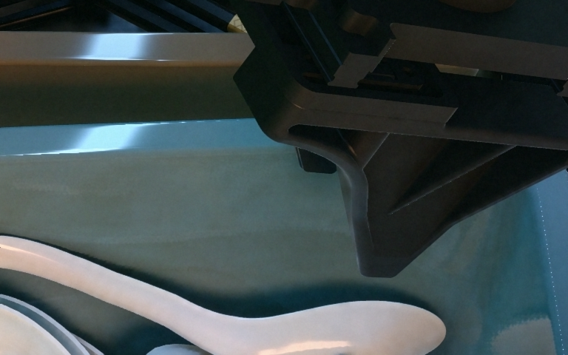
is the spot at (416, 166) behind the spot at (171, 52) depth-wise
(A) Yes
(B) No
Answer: B
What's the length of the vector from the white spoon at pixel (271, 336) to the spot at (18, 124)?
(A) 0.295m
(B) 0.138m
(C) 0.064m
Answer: B
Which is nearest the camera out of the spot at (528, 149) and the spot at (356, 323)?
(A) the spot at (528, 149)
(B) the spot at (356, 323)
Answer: A
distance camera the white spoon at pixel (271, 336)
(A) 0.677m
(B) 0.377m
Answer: A
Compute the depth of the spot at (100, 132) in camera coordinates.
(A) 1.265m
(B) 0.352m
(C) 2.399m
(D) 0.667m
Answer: D
